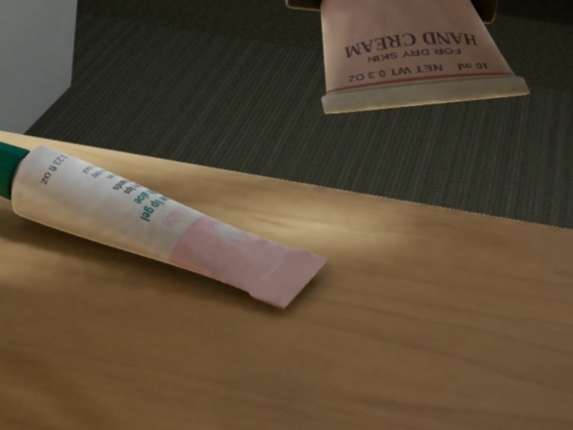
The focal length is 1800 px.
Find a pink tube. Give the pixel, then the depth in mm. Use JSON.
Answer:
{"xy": [421, 32], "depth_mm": 269}

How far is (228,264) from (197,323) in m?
0.02

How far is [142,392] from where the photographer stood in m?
0.31

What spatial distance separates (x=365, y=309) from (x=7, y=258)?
71 millimetres

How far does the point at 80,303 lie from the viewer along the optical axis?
338 millimetres

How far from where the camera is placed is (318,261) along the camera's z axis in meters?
0.36

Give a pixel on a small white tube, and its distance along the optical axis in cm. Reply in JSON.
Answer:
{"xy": [71, 179], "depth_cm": 36.0}

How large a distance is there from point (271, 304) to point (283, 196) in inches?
2.32

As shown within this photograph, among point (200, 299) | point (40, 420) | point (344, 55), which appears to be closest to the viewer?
point (344, 55)

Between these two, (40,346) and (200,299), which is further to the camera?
(200,299)

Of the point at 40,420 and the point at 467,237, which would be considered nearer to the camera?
the point at 40,420

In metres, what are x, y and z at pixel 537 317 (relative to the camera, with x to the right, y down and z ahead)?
(0.050, 0.020, 0.358)

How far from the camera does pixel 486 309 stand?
0.36 metres

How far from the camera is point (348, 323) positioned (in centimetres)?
34.4

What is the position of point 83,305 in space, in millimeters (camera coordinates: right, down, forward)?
(-38, 17, 338)

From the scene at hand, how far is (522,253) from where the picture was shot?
1.274 ft

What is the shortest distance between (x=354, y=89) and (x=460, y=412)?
0.08 m

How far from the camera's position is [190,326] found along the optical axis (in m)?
0.34

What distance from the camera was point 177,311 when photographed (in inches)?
13.40
